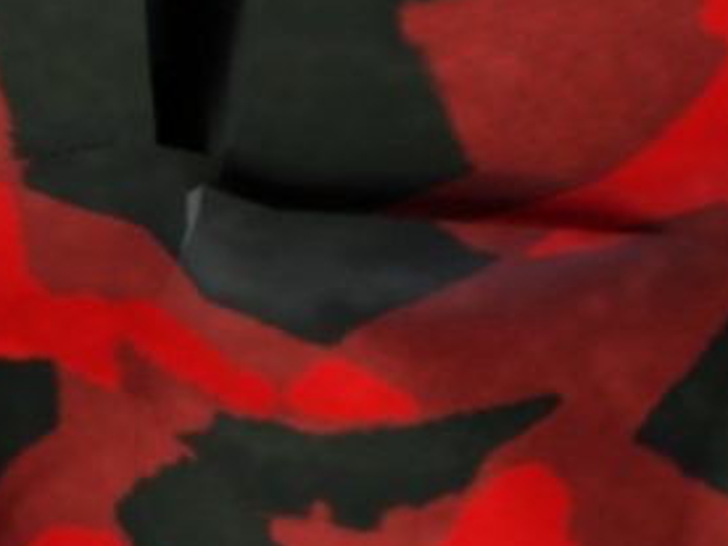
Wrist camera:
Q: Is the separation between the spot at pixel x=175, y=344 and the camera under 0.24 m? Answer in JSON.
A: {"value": true}
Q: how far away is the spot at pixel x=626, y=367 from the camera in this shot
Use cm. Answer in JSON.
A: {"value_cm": 16.3}
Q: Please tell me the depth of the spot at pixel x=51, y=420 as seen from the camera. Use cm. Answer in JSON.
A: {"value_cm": 17.7}
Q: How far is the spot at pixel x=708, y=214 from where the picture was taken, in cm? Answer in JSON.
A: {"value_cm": 14.4}
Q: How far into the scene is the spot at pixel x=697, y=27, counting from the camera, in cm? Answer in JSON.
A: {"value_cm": 12.3}
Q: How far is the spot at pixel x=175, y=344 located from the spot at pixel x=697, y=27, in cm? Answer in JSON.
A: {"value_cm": 7.4}
